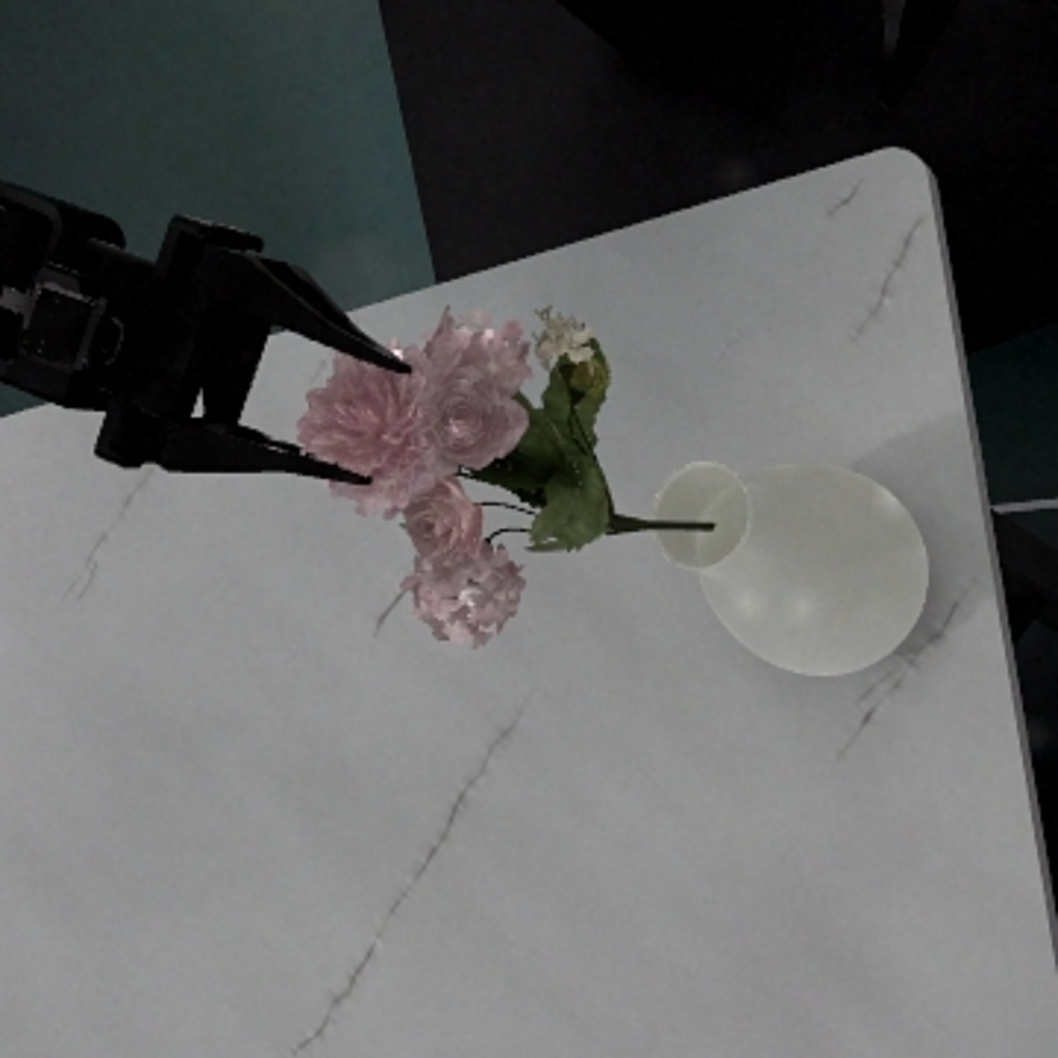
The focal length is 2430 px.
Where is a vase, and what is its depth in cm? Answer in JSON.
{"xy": [815, 595], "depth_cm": 122.2}
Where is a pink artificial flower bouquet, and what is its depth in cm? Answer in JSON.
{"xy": [357, 407], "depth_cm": 95.4}
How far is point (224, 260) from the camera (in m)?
0.940
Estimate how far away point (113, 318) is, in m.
0.900
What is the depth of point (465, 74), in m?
2.131
